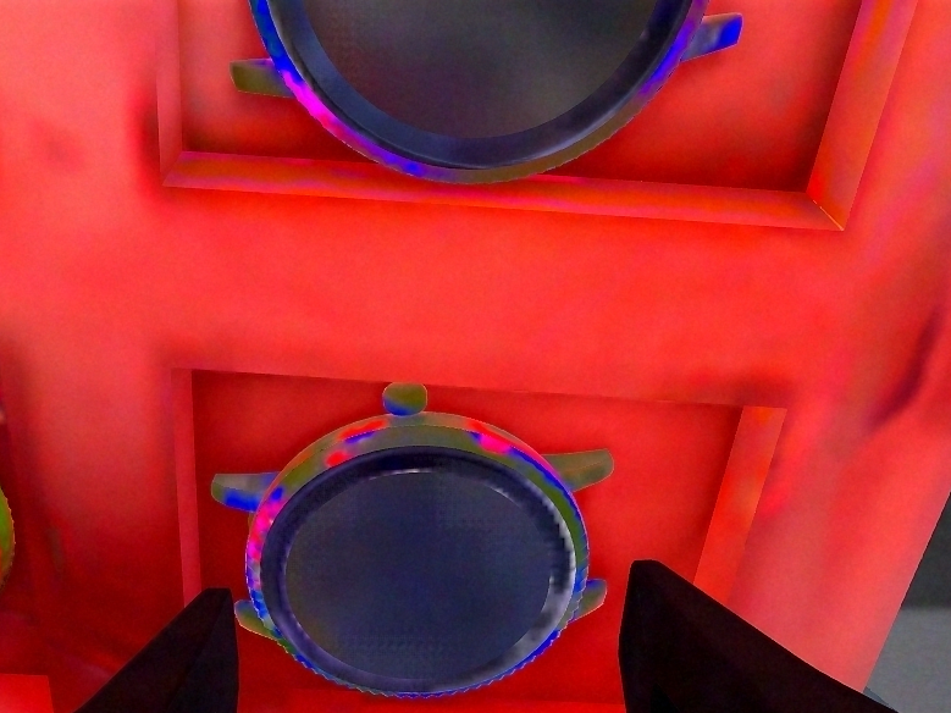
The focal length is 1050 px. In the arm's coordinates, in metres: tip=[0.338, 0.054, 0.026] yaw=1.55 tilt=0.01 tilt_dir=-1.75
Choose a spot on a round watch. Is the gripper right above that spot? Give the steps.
Round watch: at (399, 609)
Where the gripper would land: (428, 576)
Gap right in the picture ≈ -0.003 m
Gap up in the picture ≈ -0.005 m
Picture right, in the arm's axes = (cos(yaw), sin(yaw)) = (cos(1.55), sin(1.55)) = (0.021, 1.000)
Picture up, in the arm's axes = (-sin(yaw), cos(yaw)) = (-1.000, 0.021)
Move = gap right × picture right + gap up × picture up = -0.003 × (0.021, 1.000) + (-0.005) × (-1.000, 0.021) = (0.005, -0.003) m
Target = tip + move = (0.338, 0.054) + (0.005, -0.003) = (0.343, 0.051) m
Distance to move = √(0.005² + (-0.003)²) = 0.006 m
Lined up (within 0.02 m)? 0.006 < 0.02, so yes
